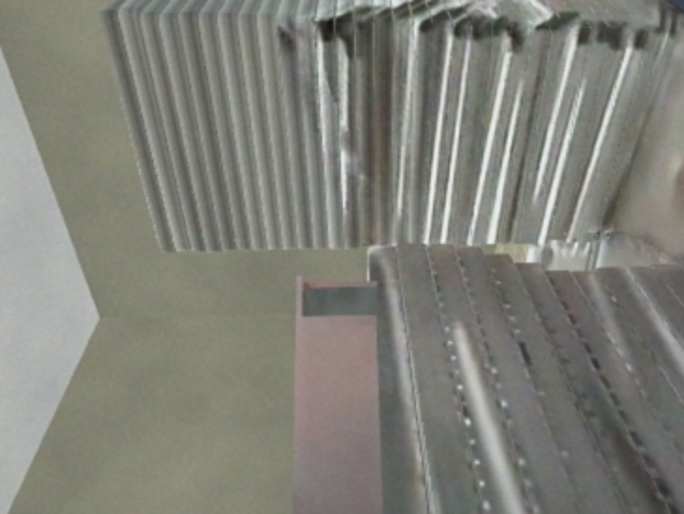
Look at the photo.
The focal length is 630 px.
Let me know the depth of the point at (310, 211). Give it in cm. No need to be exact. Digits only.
48
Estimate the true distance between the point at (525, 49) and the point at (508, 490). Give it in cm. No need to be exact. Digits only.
32
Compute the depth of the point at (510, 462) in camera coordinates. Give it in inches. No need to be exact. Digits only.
6
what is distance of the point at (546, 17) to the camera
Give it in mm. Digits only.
415
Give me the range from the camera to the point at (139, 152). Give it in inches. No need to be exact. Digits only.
18
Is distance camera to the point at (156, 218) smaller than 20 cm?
no
